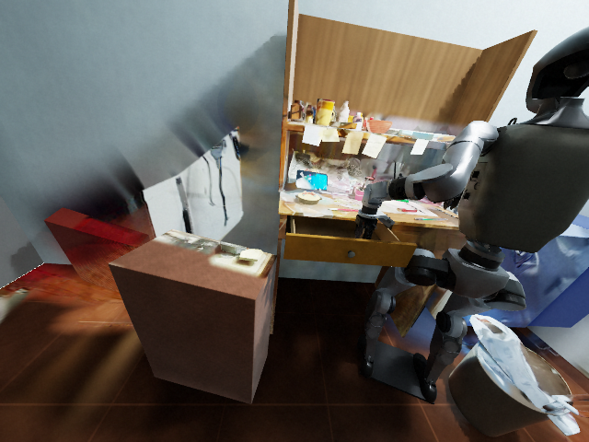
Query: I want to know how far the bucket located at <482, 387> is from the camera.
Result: 74 centimeters
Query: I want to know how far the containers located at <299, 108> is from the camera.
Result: 68 centimeters
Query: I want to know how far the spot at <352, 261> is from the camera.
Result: 62 centimeters
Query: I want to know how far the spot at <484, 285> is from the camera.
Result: 52 centimeters
